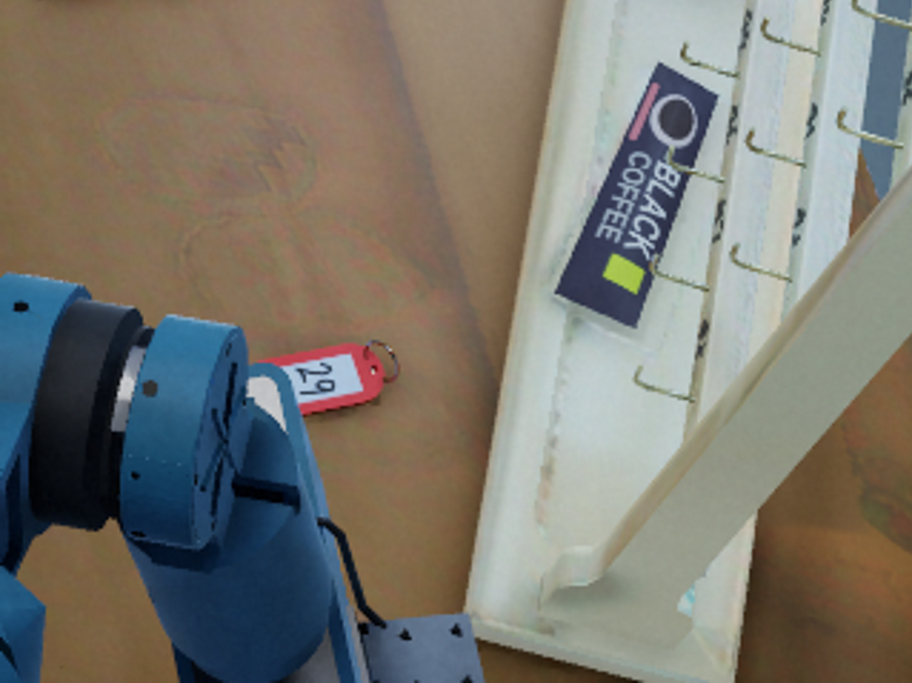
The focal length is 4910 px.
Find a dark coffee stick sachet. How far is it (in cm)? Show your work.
Position in the image: (613, 284)
Opposite edges: (606, 177), (677, 208)
Apparent size = sqrt((677 - 606)^2 + (208 - 177)^2) = 77 px
Physical size: about 2.6 cm
Depth = focal length * physical size / apparent size = 4910 * 2.6 / 77 = 165.8 cm
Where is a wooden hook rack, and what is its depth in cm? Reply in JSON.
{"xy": [610, 432], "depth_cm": 162.1}
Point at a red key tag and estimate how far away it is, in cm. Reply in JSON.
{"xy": [355, 378], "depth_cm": 160.5}
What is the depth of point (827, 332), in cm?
139.8
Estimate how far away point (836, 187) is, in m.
1.47
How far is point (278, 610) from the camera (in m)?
1.28
